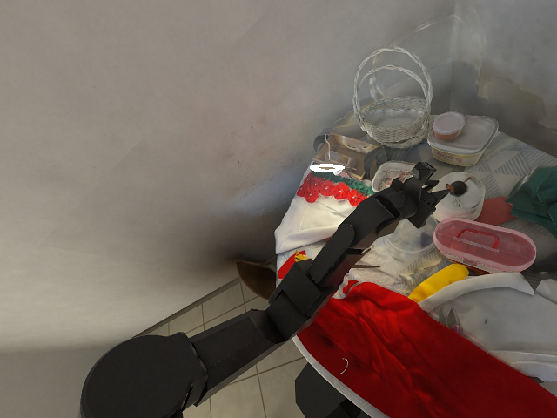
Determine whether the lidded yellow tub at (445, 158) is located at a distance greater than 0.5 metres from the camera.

Yes

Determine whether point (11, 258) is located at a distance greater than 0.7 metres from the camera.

Yes

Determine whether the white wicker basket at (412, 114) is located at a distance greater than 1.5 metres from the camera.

No

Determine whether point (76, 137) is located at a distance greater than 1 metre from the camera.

No

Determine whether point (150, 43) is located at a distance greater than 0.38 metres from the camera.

Yes

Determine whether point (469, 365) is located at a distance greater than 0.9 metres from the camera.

No

